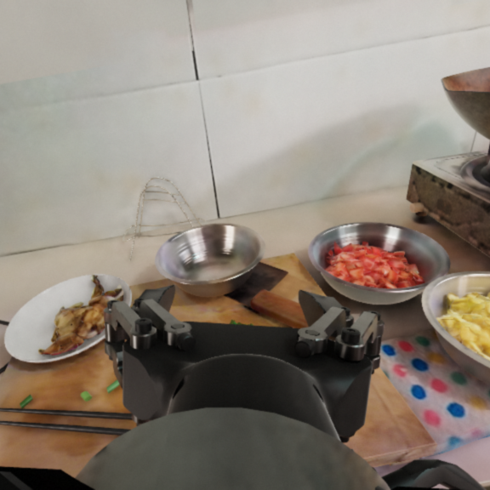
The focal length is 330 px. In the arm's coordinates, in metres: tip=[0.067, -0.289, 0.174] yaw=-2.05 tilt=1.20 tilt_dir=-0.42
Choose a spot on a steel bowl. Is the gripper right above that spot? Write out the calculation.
Steel bowl: pixel (222, 255)
Spot straight below the gripper: (252, 417)
Error right in the image: about -0.035 m
Error up in the image: about 0.280 m
Image right, in the arm's axes = (cos(yaw), sin(yaw)) = (cos(-2.05), sin(-2.05)) = (-0.461, -0.887)
Image up, in the arm's axes = (-sin(yaw), cos(yaw)) = (0.887, -0.461)
Move = error right * image right + error up * image up = -0.035 * (-0.461, -0.887) + 0.280 * (0.887, -0.461) = (0.264, -0.098) m
Goal = tip + move = (0.067, -0.289) + (0.264, -0.098) = (0.331, -0.387) m
Length of the move = sqrt(0.264^2 + (-0.098)^2) = 0.282 m
Lined up (within 0.02 m)? 0.282 >= 0.02, so no
